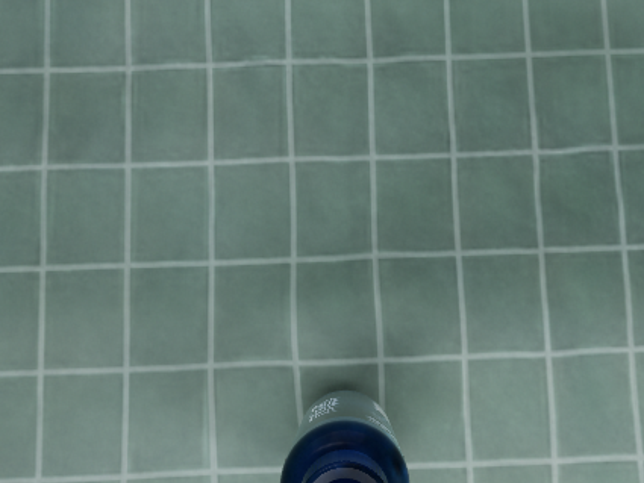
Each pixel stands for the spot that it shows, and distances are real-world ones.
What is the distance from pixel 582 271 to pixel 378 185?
0.334 feet

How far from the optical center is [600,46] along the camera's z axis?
33.0 centimetres

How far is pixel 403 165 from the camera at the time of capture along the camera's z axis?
32.8cm

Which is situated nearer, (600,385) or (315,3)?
(600,385)

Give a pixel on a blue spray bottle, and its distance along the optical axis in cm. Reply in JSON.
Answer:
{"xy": [338, 420], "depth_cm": 22.5}

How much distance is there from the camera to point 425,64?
1.088 ft

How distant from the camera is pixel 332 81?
1.091 ft

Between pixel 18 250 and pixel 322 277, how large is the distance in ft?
0.456

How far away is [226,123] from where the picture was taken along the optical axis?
0.333m

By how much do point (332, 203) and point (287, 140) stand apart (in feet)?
0.121

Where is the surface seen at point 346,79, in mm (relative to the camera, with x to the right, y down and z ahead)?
(12, -77, 333)

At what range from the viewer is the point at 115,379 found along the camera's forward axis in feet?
1.058

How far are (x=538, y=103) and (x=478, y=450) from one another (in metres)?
0.162

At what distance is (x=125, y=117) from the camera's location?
33.4 cm

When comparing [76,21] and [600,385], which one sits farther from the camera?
[76,21]

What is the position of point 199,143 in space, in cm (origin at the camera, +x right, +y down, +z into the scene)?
(-5.7, -4.6, 33.3)

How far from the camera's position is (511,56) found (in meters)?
0.330
